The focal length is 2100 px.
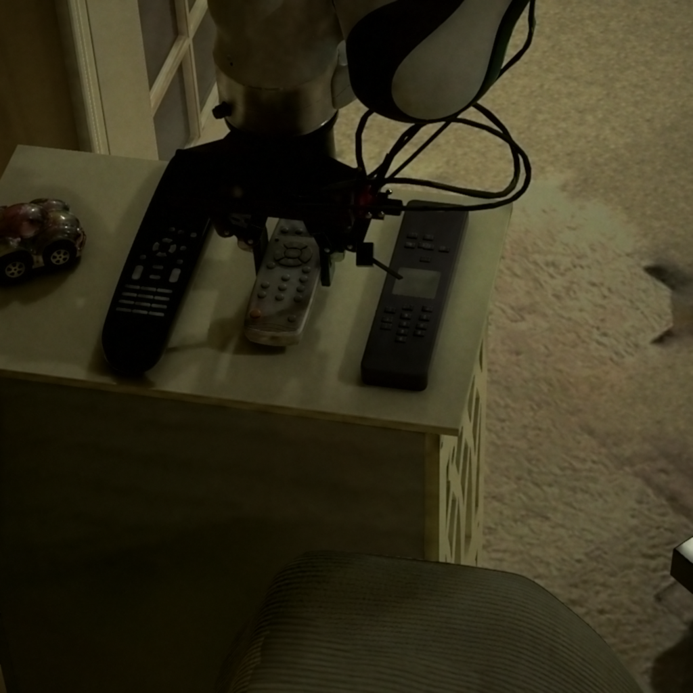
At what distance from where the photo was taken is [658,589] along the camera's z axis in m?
2.352

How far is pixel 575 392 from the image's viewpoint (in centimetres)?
257.6

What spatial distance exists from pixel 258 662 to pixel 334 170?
350 mm

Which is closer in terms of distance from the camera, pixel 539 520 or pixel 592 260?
pixel 539 520

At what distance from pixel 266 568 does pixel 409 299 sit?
0.257m

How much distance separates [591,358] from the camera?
2.617m

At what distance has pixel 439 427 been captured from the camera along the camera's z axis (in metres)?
1.525

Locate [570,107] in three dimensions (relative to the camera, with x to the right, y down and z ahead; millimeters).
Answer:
(317, -339, 2976)

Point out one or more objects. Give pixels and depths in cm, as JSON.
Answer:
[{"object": "light grey remote control", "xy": [285, 317], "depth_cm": 156.9}, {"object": "dark grey remote control", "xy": [414, 313], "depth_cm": 158.5}, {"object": "toy car", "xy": [32, 240], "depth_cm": 164.2}]

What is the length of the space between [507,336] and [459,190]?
123.8 centimetres

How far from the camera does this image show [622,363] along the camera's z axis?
2.608 metres

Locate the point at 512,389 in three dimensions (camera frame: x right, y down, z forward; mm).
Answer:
(205, 53, 2584)

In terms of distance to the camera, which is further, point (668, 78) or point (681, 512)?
point (668, 78)

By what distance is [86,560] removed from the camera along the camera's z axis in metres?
1.726

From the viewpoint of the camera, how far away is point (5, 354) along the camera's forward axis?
159.2 centimetres

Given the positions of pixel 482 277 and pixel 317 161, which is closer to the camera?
pixel 317 161

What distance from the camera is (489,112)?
149.4 centimetres

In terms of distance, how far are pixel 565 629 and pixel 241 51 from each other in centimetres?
47.6
